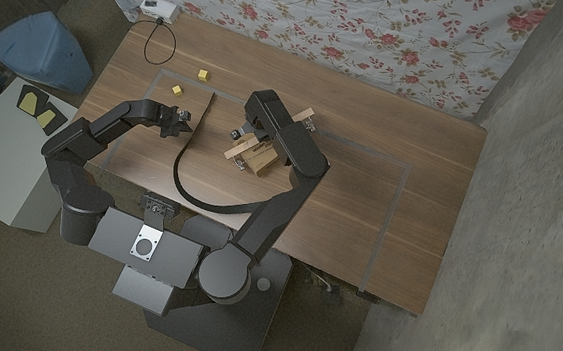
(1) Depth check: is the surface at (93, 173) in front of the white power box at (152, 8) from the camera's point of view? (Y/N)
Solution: N.
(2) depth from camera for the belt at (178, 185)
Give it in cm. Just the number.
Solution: 144
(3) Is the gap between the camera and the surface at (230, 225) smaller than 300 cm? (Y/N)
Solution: Y.
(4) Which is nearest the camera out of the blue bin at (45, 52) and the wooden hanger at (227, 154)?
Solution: wooden hanger
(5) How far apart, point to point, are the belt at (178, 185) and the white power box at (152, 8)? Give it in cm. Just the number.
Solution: 75
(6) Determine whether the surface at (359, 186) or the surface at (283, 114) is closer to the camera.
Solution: surface at (283, 114)
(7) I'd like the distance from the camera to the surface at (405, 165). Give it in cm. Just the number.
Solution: 143
